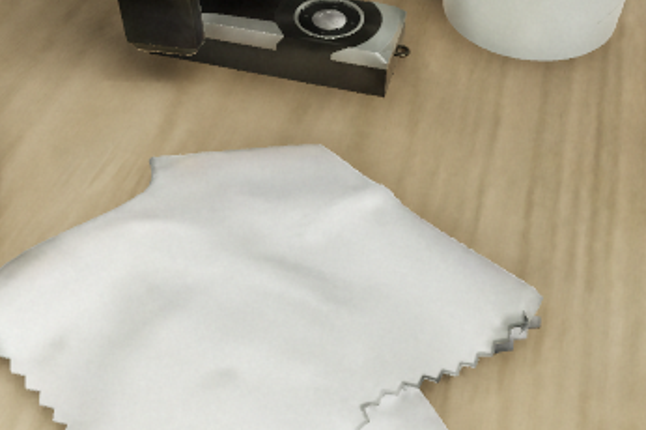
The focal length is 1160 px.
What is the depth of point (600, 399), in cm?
26.9
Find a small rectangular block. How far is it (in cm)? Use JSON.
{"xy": [249, 25], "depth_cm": 35.3}
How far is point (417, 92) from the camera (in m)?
0.356
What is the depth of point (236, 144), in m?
0.334
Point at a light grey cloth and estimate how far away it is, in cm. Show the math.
Location: (267, 268)
Endpoints: (11, 366), (476, 366)
Apparent size = 476 − 11 = 465 px
True size ≈ 10.5 cm
Distance = focal length × true size / apparent size = 1160 × 10.5 / 465 = 26.2 cm
